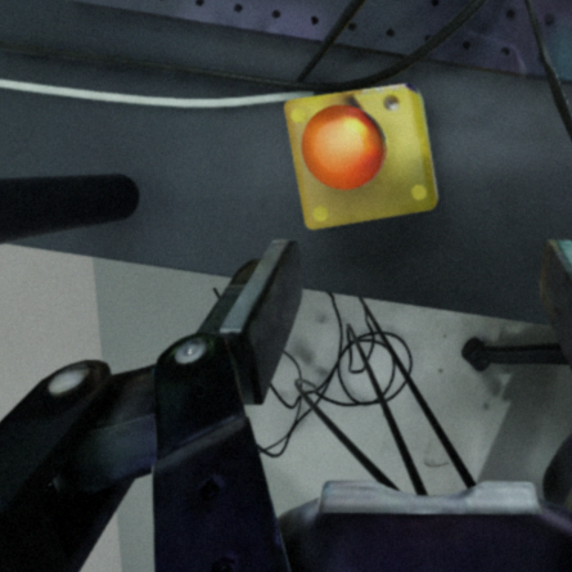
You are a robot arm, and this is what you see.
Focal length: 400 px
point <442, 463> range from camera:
1172 millimetres
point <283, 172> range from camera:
275 millimetres
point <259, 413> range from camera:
1278 millimetres
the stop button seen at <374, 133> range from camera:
168 millimetres
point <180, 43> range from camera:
270 millimetres
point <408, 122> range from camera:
193 millimetres
